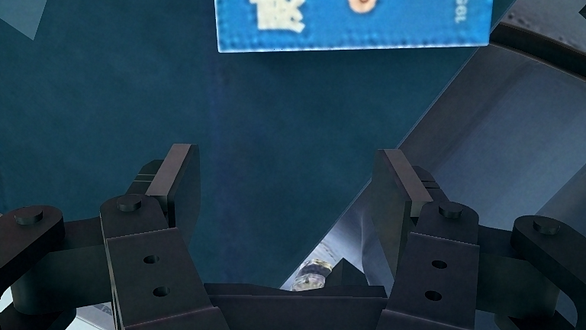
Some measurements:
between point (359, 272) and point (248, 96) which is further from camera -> Point (359, 272)
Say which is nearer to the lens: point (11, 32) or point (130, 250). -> Point (130, 250)
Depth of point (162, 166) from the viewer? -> 0.134 m
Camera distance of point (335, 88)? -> 0.229 m
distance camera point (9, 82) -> 0.247 m
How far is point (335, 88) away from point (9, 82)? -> 0.152 m
